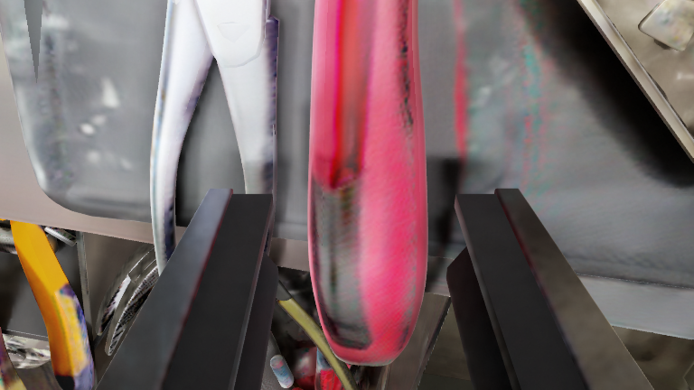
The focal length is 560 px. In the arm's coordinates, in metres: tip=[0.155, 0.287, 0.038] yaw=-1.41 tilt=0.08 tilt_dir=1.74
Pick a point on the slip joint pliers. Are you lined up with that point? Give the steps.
Slip joint pliers: pixel (254, 118)
Going straight down, the gripper lands at: (364, 220)
Gap right in the image: about -0.026 m
Gap up in the image: about 0.014 m
Image right, in the arm's axes = (cos(yaw), sin(yaw)) = (cos(-1.41), sin(-1.41)) = (0.160, -0.987)
Image up, in the arm's axes = (-sin(yaw), cos(yaw)) = (0.987, 0.160)
Move = gap right * image right + gap up * image up = -0.026 * (0.160, -0.987) + 0.014 * (0.987, 0.160) = (0.010, 0.028) m
Target = tip + move = (0.155, 0.287) + (0.010, 0.028) = (0.165, 0.315) m
Distance to move = sqrt(0.010^2 + 0.028^2) = 0.030 m
Lined up (within 0.02 m)? 0.030 >= 0.02, so no
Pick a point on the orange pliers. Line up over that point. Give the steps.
Orange pliers: pixel (49, 283)
Going straight down, the gripper lands at: (364, 220)
Gap right in the image: about -0.145 m
Gap up in the image: about -0.098 m
Image right, in the arm's axes = (cos(yaw), sin(yaw)) = (cos(-1.41), sin(-1.41)) = (0.160, -0.987)
Image up, in the arm's axes = (-sin(yaw), cos(yaw)) = (0.987, 0.160)
Move = gap right * image right + gap up * image up = -0.145 * (0.160, -0.987) + (-0.098) * (0.987, 0.160) = (-0.120, 0.127) m
Target = tip + move = (0.155, 0.287) + (-0.120, 0.127) = (0.035, 0.414) m
Distance to move = sqrt((-0.120)^2 + 0.127^2) = 0.175 m
Lined up before moving (within 0.02 m)? 0.175 >= 0.02, so no
